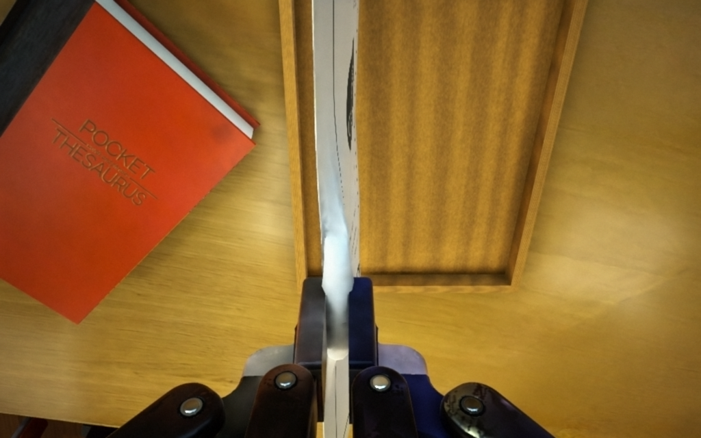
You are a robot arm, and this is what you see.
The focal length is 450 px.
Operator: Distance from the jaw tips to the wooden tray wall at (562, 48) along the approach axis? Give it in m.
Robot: 0.214 m
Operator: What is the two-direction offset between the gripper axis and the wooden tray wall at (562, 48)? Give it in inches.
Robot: right by 5.9 in, up by 2.0 in
